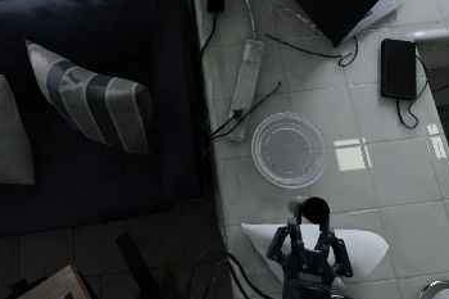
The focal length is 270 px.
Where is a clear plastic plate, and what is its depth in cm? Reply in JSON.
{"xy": [300, 162], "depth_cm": 64.7}
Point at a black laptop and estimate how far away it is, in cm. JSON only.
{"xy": [345, 4], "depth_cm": 59.6}
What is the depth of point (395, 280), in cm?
59.4
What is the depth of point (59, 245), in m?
1.499
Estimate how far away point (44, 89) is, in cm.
88.8
